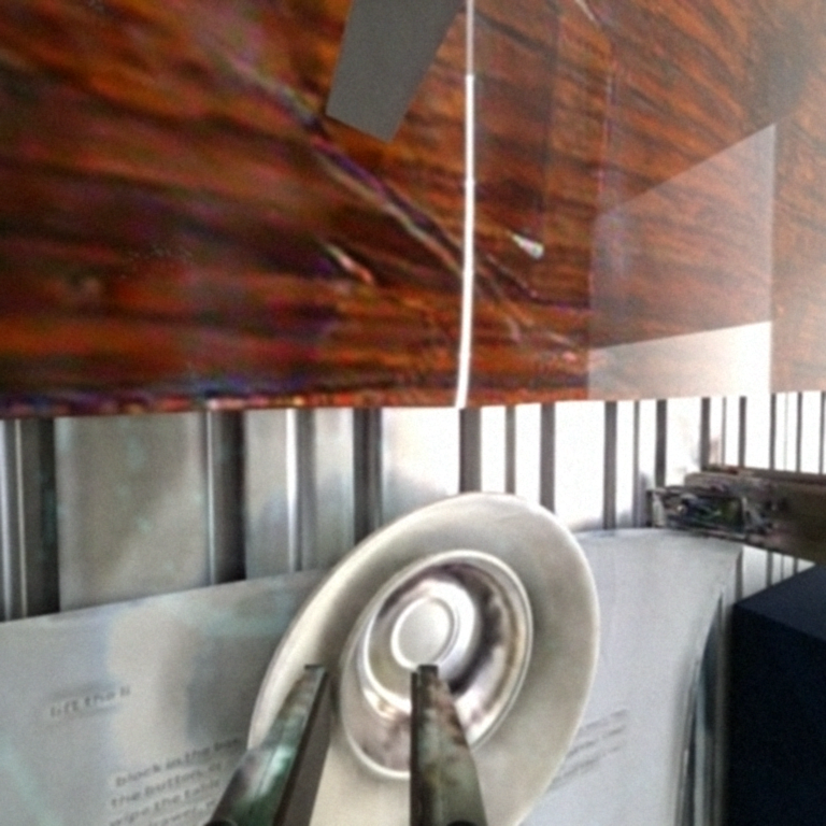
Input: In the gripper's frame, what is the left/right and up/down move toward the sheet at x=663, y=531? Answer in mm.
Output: 134 millimeters right, 13 millimeters up
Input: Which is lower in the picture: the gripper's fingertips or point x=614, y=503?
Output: the gripper's fingertips
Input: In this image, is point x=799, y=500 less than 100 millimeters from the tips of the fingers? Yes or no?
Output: no
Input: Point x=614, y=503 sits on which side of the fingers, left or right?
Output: right
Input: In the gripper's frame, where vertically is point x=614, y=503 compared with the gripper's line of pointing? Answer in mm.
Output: 28 millimeters up
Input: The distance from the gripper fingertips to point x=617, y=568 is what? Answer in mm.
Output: 129 millimeters
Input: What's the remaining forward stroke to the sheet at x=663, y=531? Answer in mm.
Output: 83 millimeters
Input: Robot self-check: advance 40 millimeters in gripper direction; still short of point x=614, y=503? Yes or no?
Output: yes
